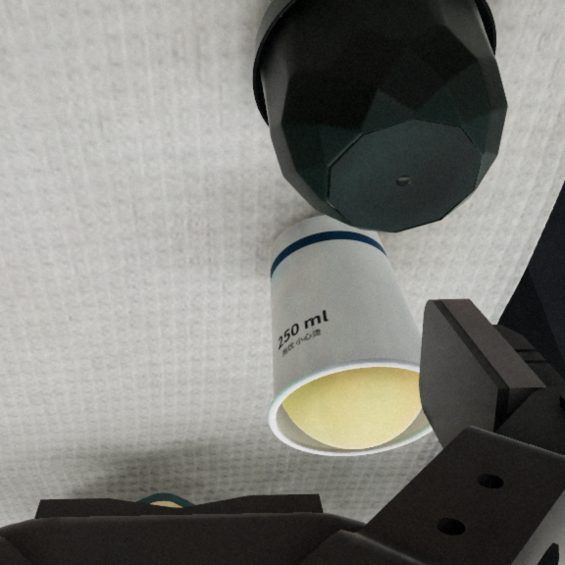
What forward advance puts the fingertips level with point column 296, row 180?
A) 4.2 in B) 8.9 in C) 2.9 in D) 6.1 in
A)
How far is point column 463, row 148 from my fingertips?
A) 8.1 in B) 2.8 in C) 4.7 in
C)
What is the projected distance from the fingertips to point column 366, row 201 along the approach direction?
A) 3.9 in B) 6.8 in
A)
I need to point straight at point column 296, row 180. How much left/right, how much up/down?
A) right by 1.3 in, up by 0.3 in B) left by 1.3 in, up by 0.3 in
A)
Quick one: lateral offset from the jaws to point column 366, row 201?
A) left by 2.1 in B) right by 2.1 in
B)
